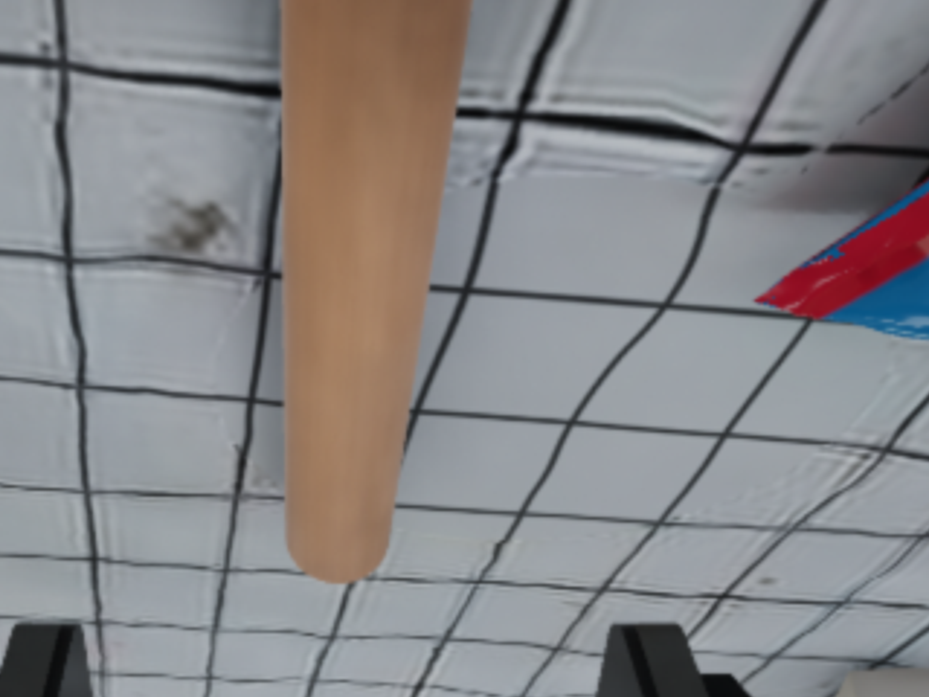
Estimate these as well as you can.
Distance from the jaw tips to the spot at column 370, row 42 along the approach axis? Round it.
6 cm
Is the spot at column 419, row 315 located on the left relative to the gripper in this image?
no
Looking down the gripper's axis, how far ahead of the tips is the spot at column 419, row 315? Round it.
9 cm
gripper axis vs the spot at column 370, row 42: inside 4 cm?
no
